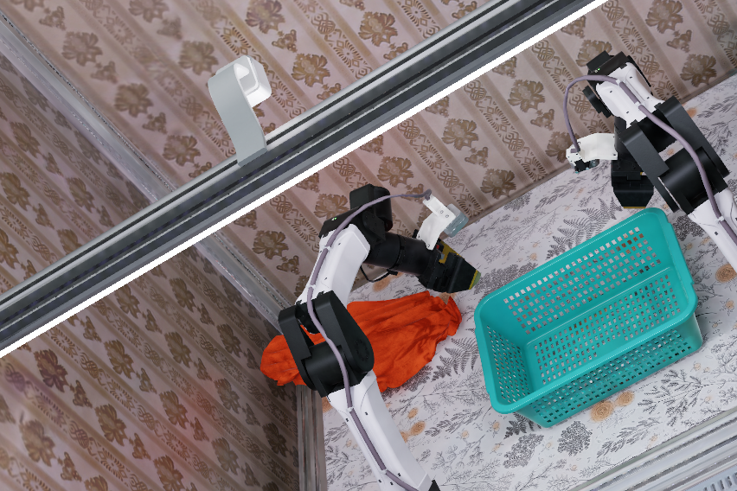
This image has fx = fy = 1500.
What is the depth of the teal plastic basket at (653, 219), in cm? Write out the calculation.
Real size ≈ 35.6 cm
Edge pixels: (484, 377), (689, 269)
Size in the image = sqrt((689 - 484)^2 + (377 - 269)^2) = 232 px
Distance = focal length * real size / size in the image = 1500 * 35.6 / 232 = 230.2 cm
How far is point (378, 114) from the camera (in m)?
1.392
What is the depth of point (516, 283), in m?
2.420
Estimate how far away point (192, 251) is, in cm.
273.1
